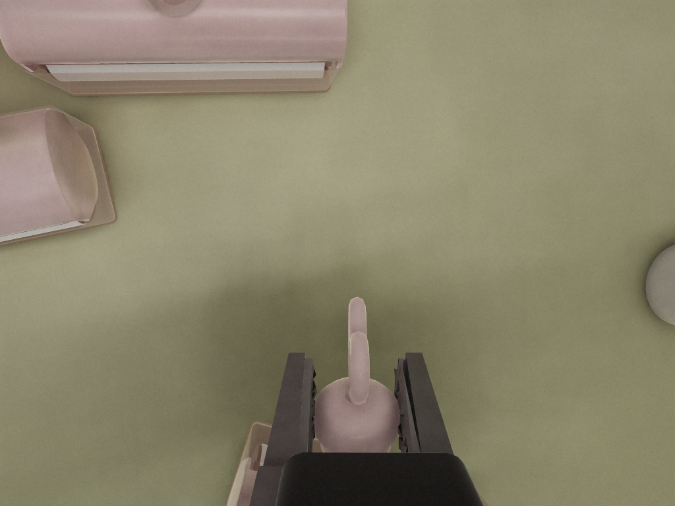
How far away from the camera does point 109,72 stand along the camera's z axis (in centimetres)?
20.5

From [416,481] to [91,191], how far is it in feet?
0.613

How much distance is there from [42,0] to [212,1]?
52 millimetres

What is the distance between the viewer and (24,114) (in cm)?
18.3

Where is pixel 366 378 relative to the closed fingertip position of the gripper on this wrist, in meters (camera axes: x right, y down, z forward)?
(0.001, -0.007, -0.033)

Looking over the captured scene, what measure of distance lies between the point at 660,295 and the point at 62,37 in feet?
0.879

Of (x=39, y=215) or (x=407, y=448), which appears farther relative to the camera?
(x=39, y=215)

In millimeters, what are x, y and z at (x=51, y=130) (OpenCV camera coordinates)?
(-95, -41, 184)

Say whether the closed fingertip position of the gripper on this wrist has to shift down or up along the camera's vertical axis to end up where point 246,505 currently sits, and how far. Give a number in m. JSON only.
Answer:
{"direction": "down", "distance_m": 0.056}

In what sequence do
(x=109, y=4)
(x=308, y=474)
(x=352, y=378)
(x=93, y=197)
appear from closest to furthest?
(x=308, y=474) → (x=352, y=378) → (x=109, y=4) → (x=93, y=197)

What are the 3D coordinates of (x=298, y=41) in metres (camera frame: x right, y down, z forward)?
(-0.013, -0.072, 0.189)

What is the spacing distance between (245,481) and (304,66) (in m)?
0.155

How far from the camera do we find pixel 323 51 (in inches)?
7.58

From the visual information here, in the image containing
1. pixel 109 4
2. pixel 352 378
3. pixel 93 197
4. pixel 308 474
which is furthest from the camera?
pixel 93 197

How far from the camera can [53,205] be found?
0.600 ft

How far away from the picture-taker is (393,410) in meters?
0.138

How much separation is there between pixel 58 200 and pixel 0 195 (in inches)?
0.68

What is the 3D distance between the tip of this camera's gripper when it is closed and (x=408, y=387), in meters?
0.017

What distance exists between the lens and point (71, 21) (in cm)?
17.7

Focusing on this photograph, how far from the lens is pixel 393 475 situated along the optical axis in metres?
0.066

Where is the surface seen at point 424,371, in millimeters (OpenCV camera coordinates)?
(22, 30, 141)

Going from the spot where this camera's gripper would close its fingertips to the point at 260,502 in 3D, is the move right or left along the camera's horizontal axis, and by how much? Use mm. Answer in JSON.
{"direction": "left", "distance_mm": 19}

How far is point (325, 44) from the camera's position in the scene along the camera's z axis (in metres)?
0.190

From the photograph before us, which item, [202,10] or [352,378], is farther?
[202,10]

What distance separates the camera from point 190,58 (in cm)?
19.2

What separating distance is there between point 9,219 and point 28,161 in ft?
0.069

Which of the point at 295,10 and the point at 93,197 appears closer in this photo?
the point at 295,10
